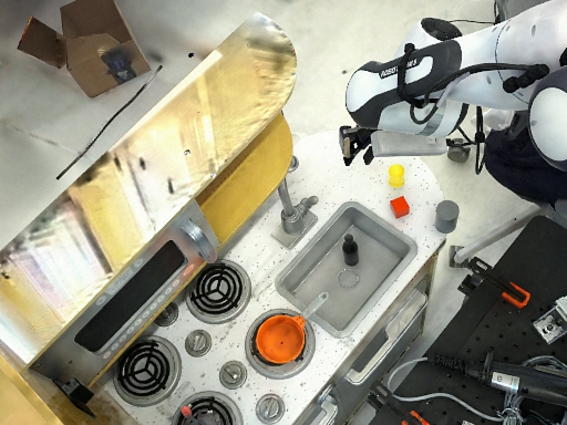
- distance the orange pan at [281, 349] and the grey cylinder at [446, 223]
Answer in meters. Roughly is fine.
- roughly 0.4 m
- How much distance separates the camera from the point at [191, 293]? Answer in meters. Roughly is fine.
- roughly 1.3 m
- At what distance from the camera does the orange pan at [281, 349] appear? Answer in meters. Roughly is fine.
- roughly 1.2 m
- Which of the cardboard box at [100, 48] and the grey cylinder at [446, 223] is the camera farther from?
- the cardboard box
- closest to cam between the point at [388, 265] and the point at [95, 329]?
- the point at [95, 329]
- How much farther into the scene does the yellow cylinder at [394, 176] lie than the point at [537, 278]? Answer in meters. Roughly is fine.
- roughly 0.2 m
